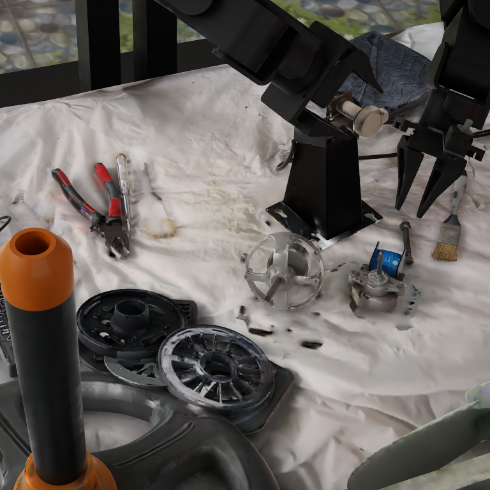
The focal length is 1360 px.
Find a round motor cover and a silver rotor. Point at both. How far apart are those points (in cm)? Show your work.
Round motor cover: pixel (255, 388), depth ≈ 139.1 cm
Silver rotor: pixel (289, 262), depth ≈ 150.2 cm
Offset in the image plane ≈ 13.3 cm
Depth offset = 150.2 - 139.1 = 11.1 cm
Straight-line distance = √(offset in the image plane² + depth offset²) = √(13.3² + 11.1²) = 17.3 cm
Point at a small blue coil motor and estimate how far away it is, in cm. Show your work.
Location: (370, 293)
Edges: (351, 269), (403, 282)
Span in the image = √((403 - 351)² + (282 - 269)²) = 54 px
Physical span ≈ 6.0 cm
Depth = focal length × physical span / span in the image = 1360 × 6.0 / 54 = 151.1 cm
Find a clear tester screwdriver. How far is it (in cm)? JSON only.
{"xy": [127, 192], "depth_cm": 163.0}
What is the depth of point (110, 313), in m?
1.467
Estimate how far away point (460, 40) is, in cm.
155.9
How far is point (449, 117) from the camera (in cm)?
155.9
